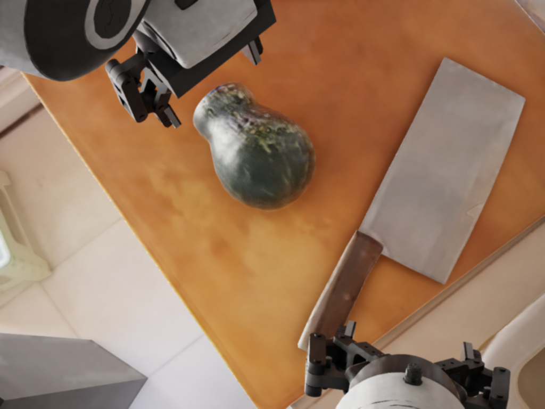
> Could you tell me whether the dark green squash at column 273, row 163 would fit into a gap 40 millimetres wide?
nope
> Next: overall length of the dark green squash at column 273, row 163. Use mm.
134
